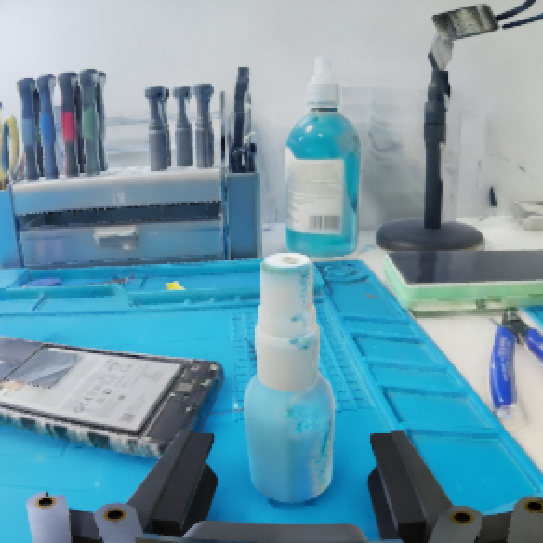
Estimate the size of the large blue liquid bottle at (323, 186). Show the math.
True size ≈ 14.0 cm
Edges: (323, 107), (323, 258)
Size in pixels = 258 − 107 = 151 px
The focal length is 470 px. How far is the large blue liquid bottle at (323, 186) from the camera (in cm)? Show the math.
Distance = focal length × true size / size in pixels = 470 × 14.0 / 151 = 43.6 cm
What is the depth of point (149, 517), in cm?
10.3
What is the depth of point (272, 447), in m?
0.148
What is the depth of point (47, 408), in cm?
19.4
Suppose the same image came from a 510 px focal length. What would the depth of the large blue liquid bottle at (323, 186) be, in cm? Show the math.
Distance = focal length × true size / size in pixels = 510 × 14.0 / 151 = 47.3 cm
